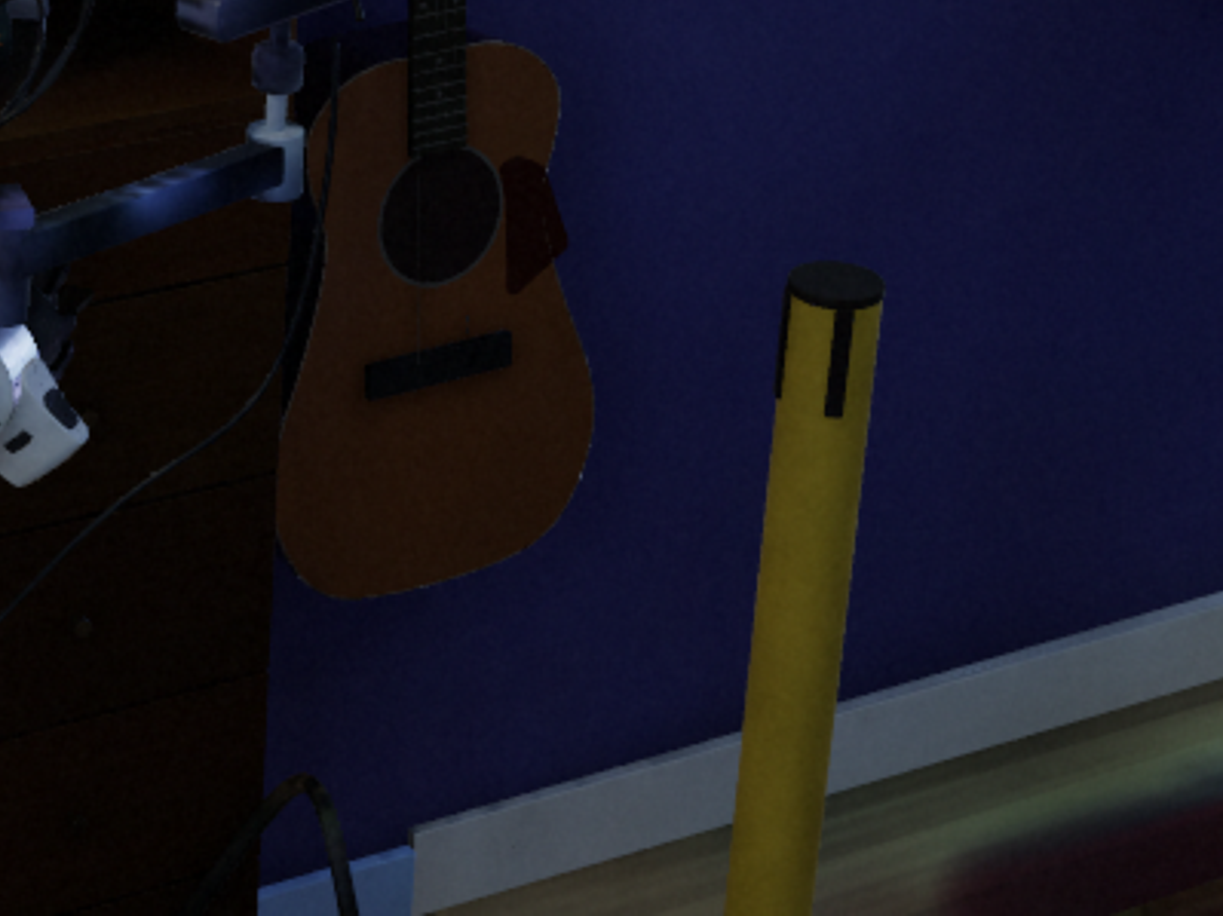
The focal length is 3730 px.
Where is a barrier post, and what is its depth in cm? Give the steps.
Position in the image: (798, 654)
Opposite edges: (757, 585), (848, 595)
Size in the image = √((848 − 757)² + (595 − 585)²) = 92 px
True size ≈ 6.7 cm
Distance = focal length × true size ÷ size in the image = 3730 × 6.7 ÷ 92 = 271.6 cm
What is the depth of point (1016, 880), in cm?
381.5
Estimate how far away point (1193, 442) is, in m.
4.062
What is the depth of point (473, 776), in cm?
371.3
